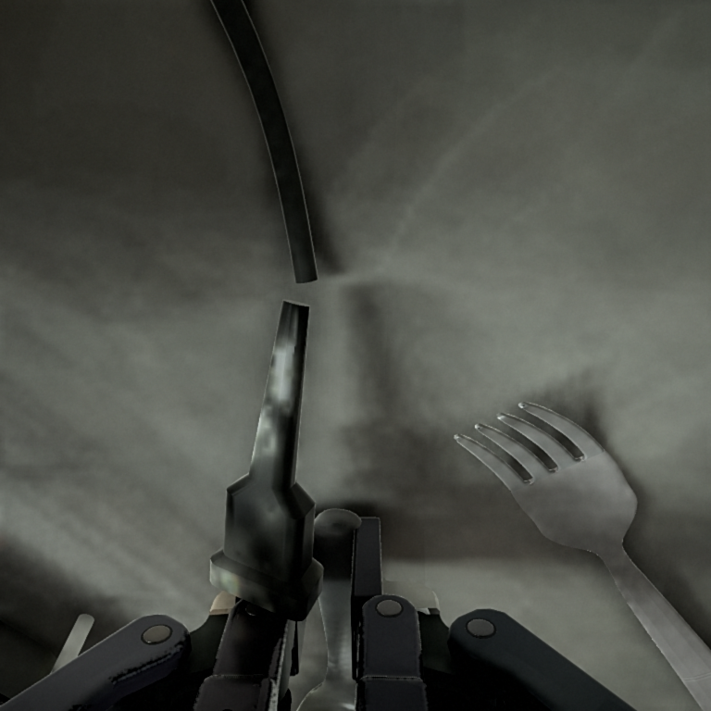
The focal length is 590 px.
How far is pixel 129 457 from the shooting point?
0.517ft

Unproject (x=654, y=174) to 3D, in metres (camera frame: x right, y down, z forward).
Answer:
(0.056, -0.034, 0.111)

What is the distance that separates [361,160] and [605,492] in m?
0.105

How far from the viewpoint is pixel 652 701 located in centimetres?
21.0

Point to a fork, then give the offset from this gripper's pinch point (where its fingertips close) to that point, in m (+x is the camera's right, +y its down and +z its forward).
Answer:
(591,518), offset (0.069, -0.011, -0.008)

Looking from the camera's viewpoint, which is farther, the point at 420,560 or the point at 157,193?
the point at 420,560

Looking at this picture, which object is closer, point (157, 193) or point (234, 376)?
point (157, 193)

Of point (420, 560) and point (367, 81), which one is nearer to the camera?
point (367, 81)

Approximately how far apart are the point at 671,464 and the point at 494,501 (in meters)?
0.045

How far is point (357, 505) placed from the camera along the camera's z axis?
0.163m

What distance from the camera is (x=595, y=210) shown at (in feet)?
0.377

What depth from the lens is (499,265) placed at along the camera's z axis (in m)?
0.122

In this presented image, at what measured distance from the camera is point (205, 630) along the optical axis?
0.398 ft

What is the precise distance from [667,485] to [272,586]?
0.105m

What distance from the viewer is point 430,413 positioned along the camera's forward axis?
144 millimetres

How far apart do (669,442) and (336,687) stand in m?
0.137

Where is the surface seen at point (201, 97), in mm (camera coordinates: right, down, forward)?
(-28, -47, 107)

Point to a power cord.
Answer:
(255,564)

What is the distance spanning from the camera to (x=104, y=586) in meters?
0.189
